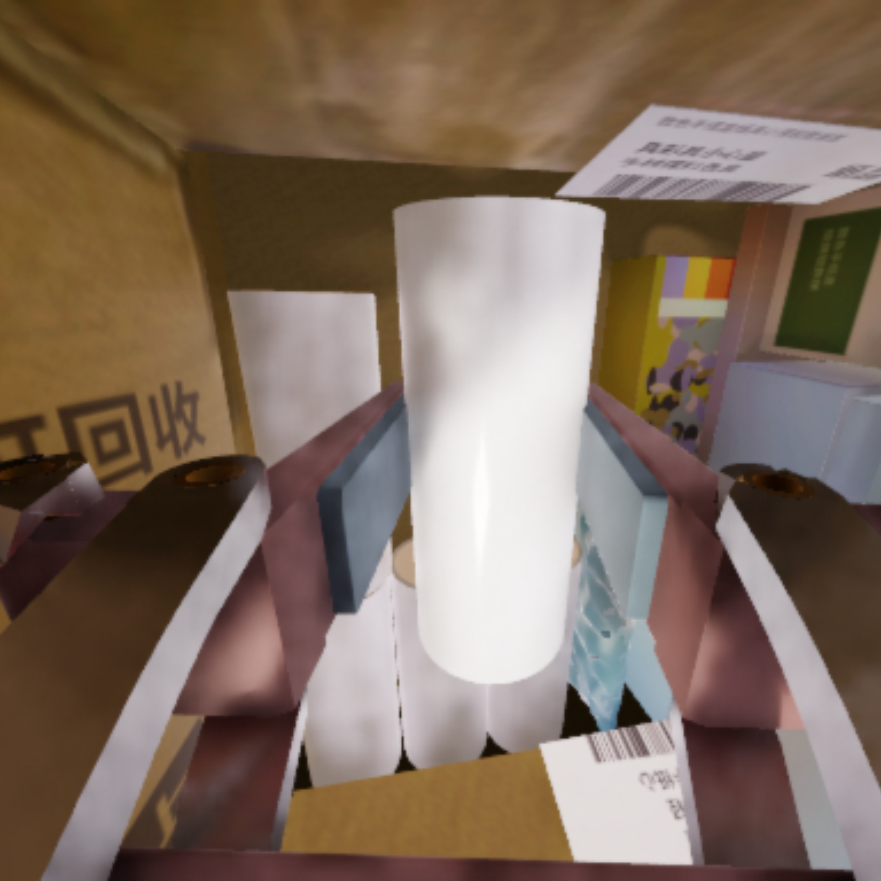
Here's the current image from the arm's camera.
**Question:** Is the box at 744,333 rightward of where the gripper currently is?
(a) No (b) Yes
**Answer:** b

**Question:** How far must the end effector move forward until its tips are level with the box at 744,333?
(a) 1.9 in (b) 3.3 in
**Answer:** a

